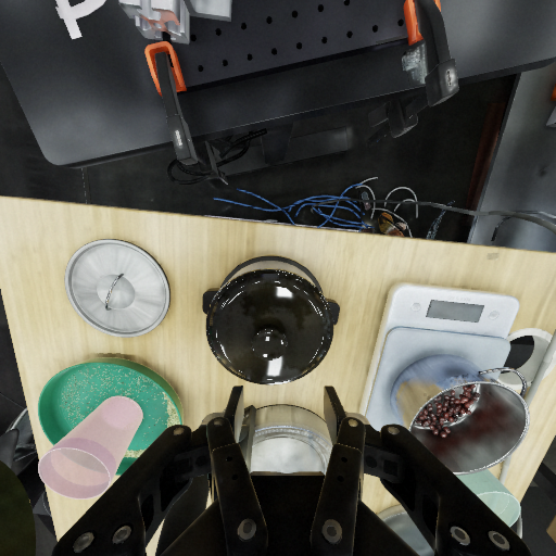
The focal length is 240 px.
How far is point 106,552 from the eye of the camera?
0.229 ft

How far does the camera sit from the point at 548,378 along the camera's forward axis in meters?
0.328

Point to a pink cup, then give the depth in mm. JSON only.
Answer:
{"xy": [68, 474], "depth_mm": 282}

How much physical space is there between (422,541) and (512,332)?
375mm

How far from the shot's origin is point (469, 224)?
3.457ft

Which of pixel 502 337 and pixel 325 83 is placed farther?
pixel 502 337

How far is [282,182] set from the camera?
100.6 centimetres

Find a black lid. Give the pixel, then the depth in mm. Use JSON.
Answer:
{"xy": [262, 312], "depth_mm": 216}

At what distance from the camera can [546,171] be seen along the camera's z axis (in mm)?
876

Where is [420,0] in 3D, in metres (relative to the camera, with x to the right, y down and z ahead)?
(0.132, -0.256, 0.224)

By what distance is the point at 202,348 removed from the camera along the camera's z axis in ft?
1.030

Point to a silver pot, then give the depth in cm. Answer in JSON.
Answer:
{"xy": [496, 440], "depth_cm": 26.8}

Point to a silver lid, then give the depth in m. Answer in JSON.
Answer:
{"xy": [110, 283], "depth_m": 0.284}

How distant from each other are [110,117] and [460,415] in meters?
0.538

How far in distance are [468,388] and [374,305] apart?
0.494ft

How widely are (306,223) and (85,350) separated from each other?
0.889 meters

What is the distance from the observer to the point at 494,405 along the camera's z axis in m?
0.279

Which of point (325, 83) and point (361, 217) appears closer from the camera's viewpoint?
point (325, 83)

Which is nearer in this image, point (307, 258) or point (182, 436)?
point (182, 436)

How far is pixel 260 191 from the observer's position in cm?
101.5

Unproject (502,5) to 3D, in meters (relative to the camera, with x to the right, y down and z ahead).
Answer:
(0.226, -0.275, 0.246)
